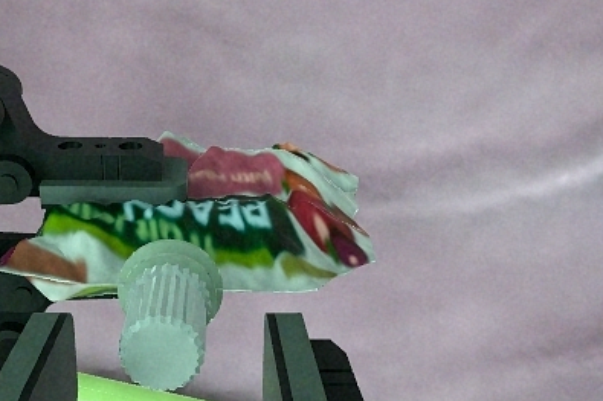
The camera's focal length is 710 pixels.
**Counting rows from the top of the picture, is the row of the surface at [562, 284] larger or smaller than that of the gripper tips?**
Smaller.

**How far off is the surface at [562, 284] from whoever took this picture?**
Roughly 0.277 m.

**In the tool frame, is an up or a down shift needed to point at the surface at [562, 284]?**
Down.

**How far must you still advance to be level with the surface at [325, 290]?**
Roughly 0.167 m.

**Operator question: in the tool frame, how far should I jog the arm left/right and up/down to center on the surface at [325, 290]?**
0.057 m to the right / 0.063 m down.

